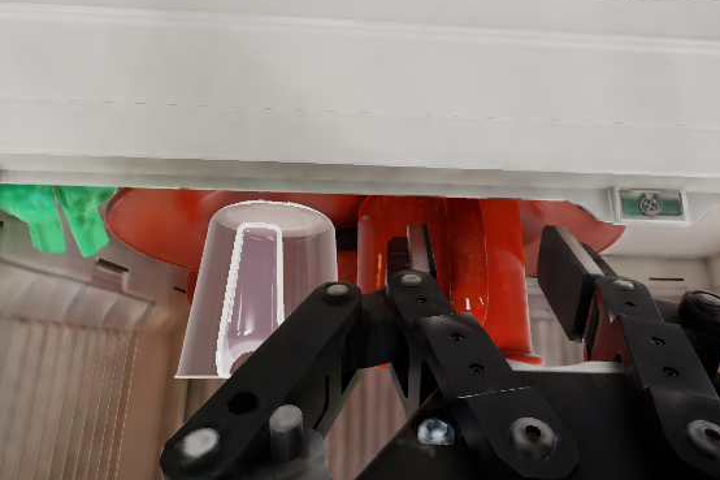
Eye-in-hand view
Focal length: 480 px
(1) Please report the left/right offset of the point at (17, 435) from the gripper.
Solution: Left 189 mm.
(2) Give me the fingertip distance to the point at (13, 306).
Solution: 191 mm.
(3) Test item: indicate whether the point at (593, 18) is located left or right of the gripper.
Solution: Right.
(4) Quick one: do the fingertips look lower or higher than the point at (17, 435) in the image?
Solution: Higher.
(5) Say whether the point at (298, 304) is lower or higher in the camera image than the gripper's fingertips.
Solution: Lower.
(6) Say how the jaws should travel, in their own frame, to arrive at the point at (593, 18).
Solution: Right 32 mm, up 75 mm, forward 7 mm.
